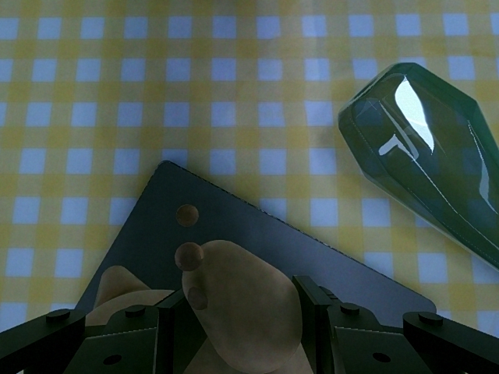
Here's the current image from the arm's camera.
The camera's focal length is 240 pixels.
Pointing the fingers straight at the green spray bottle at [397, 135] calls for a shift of 0.108 m right and 0.095 m up.
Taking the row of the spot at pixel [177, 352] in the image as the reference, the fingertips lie above it.
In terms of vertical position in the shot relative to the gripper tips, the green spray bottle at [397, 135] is further up.
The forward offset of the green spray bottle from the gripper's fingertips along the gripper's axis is 0.061 m.
